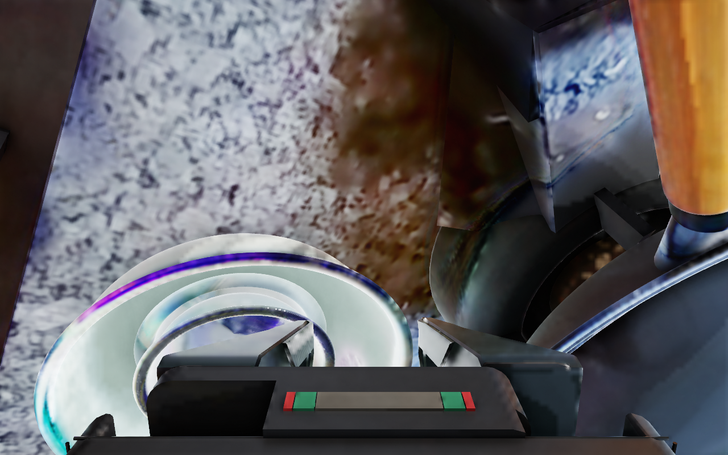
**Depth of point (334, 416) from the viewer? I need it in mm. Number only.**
92

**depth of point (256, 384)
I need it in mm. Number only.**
103

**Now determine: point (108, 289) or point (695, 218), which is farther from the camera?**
point (108, 289)

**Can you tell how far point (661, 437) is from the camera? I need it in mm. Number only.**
89

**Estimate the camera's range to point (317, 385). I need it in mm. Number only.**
101

